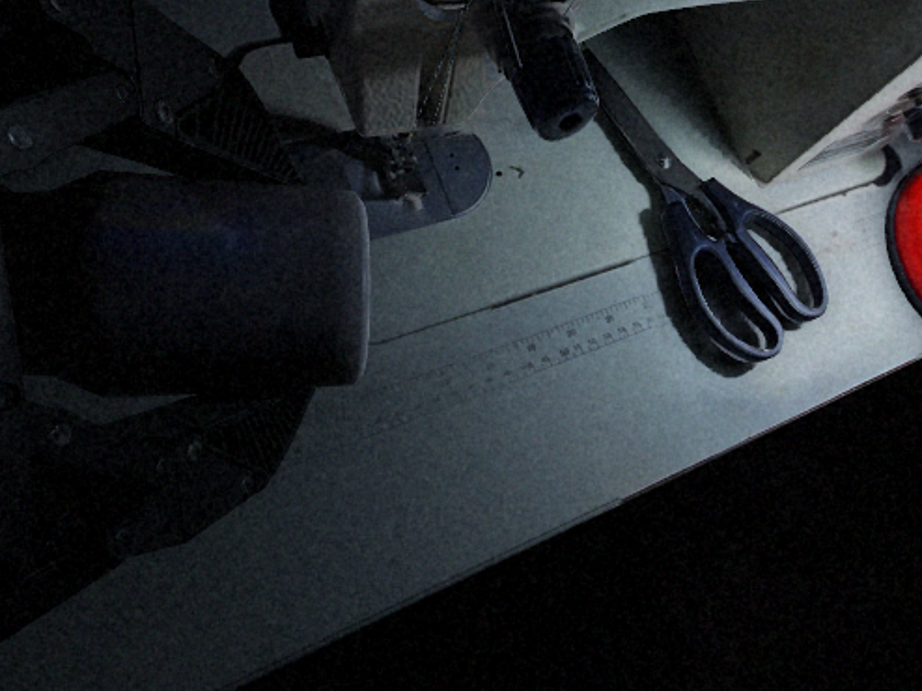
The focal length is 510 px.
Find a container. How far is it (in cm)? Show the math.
Position in the image: (155, 251)
Endpoints: (182, 177), (182, 394)
Size in the image = 394 - 177 = 217 px
True size ~ 6.0 cm
Depth = focal length * true size / size in the image = 510 * 6.0 / 217 = 14.1 cm
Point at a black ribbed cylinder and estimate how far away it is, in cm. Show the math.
Position in the image: (540, 84)
Endpoints: (521, 106), (589, 72)
Size in the image = sqrt((589 - 521)**2 + (106 - 72)**2) = 76 px
True size ~ 2.2 cm
Depth = focal length * true size / size in the image = 510 * 2.2 / 76 = 14.8 cm
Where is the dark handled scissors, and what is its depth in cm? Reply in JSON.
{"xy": [676, 219], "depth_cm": 30.3}
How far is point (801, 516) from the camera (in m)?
1.161
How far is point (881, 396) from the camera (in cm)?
127.8
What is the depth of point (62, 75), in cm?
9.5
